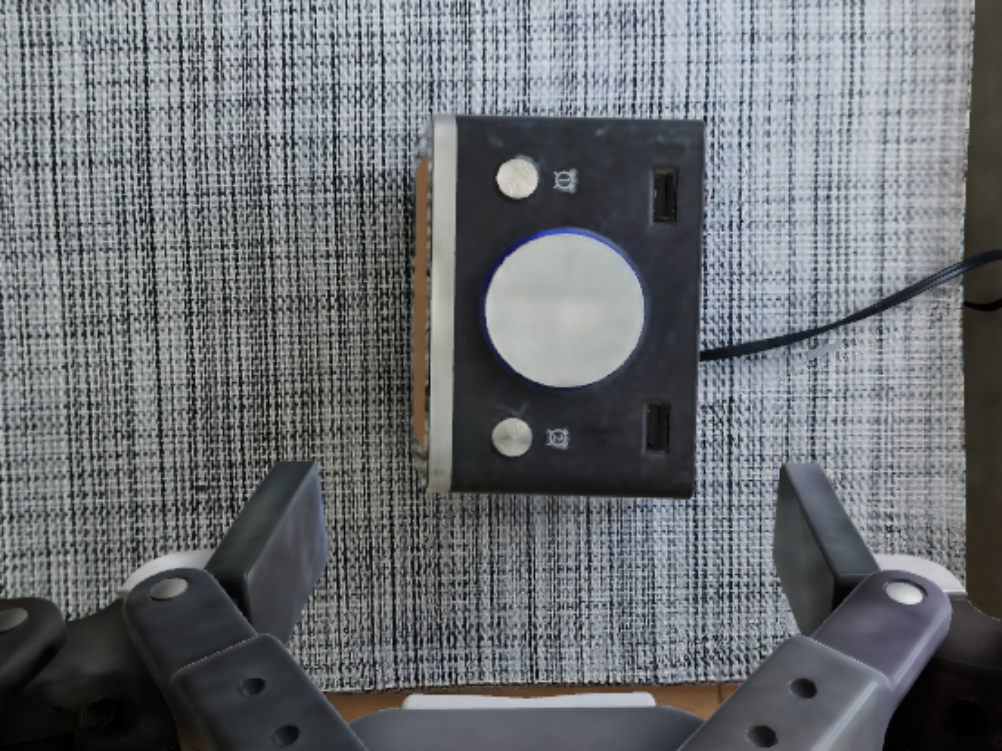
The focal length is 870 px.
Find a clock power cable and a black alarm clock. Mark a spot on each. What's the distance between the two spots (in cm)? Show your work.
Clock power cable: pixel (720, 353), depth: about 27.9 cm
Black alarm clock: pixel (514, 283), depth: about 21.3 cm
Difference across the image: about 6.5 cm
Depth difference = 27.9 - 21.3 = 6.6 cm
Distance = sqrt(difference across the image^2 + depth difference^2) = sqrt(6.5^2 + 6.6^2) = 9.3 cm
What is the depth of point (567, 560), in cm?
28.9
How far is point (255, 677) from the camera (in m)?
0.096
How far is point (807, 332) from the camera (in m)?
0.279
